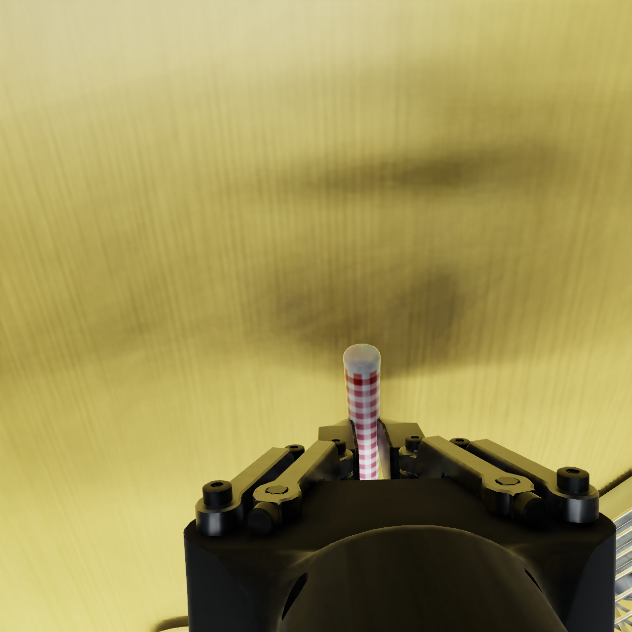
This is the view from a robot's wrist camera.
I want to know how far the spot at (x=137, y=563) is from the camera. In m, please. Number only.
0.35
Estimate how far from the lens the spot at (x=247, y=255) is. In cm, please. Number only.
24
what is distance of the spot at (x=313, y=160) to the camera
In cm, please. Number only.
22
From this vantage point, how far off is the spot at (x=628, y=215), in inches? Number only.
9
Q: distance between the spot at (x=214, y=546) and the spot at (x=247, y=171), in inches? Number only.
6
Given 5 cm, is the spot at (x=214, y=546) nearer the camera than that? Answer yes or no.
no
